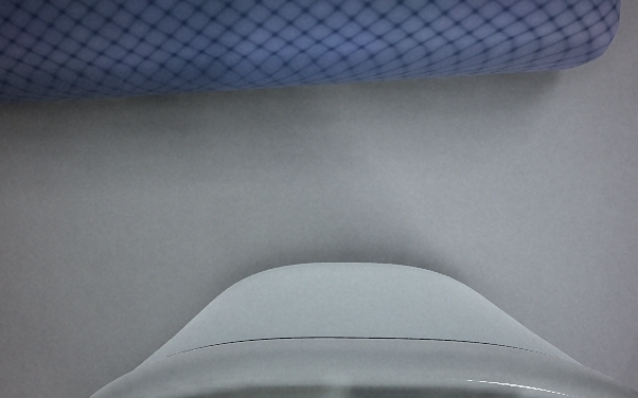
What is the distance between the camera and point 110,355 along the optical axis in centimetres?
23.3

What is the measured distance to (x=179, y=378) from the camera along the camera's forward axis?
0.322 ft

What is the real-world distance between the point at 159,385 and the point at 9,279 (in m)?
0.164

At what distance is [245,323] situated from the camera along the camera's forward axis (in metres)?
0.132

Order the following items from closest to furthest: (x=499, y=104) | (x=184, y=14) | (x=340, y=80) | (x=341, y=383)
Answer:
1. (x=341, y=383)
2. (x=184, y=14)
3. (x=340, y=80)
4. (x=499, y=104)

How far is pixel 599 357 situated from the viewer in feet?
0.753

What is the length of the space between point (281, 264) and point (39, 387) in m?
0.105

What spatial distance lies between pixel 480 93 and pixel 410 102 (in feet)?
0.084

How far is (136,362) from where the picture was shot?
0.233 metres

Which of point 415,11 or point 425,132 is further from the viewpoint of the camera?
point 425,132

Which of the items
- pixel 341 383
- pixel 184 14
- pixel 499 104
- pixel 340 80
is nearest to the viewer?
pixel 341 383

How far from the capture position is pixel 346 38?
0.177 m

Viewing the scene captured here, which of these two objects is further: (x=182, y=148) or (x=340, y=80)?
(x=182, y=148)

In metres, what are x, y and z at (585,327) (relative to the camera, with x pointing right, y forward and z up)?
(0.099, 0.229, -0.048)

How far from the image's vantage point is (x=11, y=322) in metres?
0.234

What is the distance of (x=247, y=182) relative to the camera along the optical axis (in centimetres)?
22.9

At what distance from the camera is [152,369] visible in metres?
0.104

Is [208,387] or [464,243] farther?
[464,243]

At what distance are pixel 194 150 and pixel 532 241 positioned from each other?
0.130 m

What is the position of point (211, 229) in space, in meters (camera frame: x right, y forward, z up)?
(-0.040, 0.230, -0.011)

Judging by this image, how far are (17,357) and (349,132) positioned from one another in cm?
15.3

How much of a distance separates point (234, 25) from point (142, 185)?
8.3 centimetres

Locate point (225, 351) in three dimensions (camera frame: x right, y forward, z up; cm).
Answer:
(-1.6, 10.4, -2.6)
